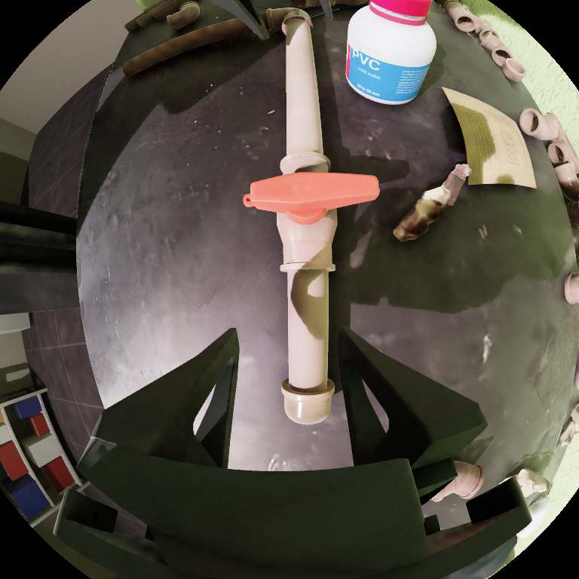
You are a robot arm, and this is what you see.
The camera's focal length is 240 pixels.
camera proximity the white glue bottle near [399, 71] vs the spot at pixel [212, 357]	the spot at pixel [212, 357]
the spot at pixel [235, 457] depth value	18.6 cm
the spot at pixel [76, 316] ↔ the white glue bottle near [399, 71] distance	175.8 cm
